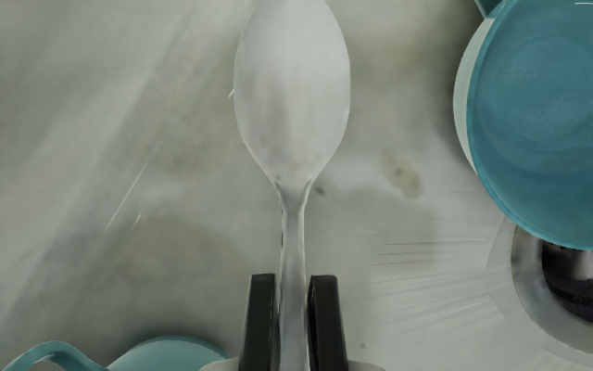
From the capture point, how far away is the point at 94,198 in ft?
0.616

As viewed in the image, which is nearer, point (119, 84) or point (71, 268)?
point (119, 84)

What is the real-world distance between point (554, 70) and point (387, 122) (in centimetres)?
7.0

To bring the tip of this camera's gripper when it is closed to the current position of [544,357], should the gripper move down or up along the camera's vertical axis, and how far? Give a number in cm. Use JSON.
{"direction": "down", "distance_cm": 5.3}

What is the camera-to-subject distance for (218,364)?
10.8 centimetres

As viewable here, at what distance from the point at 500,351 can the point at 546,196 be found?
8.7cm

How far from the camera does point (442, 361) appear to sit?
0.224m

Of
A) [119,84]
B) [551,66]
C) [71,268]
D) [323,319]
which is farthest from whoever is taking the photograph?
[71,268]

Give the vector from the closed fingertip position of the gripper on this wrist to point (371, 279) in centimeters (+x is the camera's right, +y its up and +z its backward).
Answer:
(3.7, -1.2, -8.1)

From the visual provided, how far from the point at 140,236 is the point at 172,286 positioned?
0.028 metres

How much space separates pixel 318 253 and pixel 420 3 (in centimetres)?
11.6

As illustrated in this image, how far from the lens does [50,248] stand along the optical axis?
186 mm

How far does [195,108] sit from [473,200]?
130mm

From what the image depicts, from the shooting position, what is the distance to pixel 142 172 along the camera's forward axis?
0.195 m

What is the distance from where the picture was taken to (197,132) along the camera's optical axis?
0.195 metres

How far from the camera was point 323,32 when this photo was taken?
0.118 metres

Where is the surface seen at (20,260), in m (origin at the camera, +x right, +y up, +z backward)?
(-0.101, -0.027, -0.166)

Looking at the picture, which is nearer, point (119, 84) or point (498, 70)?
point (119, 84)

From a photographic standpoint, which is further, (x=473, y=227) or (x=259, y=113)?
(x=473, y=227)

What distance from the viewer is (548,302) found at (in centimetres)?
21.5

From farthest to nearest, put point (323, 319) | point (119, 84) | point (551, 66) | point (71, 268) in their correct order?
1. point (71, 268)
2. point (551, 66)
3. point (119, 84)
4. point (323, 319)

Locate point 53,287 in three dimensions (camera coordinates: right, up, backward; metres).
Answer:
(-0.110, -0.046, -0.204)

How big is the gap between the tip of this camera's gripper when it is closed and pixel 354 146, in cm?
8.6

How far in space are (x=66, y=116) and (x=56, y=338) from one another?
0.463ft

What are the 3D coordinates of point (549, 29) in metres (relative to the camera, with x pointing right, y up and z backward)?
(0.101, 0.062, -0.180)

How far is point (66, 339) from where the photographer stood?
22.2cm

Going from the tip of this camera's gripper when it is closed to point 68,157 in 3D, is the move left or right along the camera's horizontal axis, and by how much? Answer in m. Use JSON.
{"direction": "left", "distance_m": 0.073}
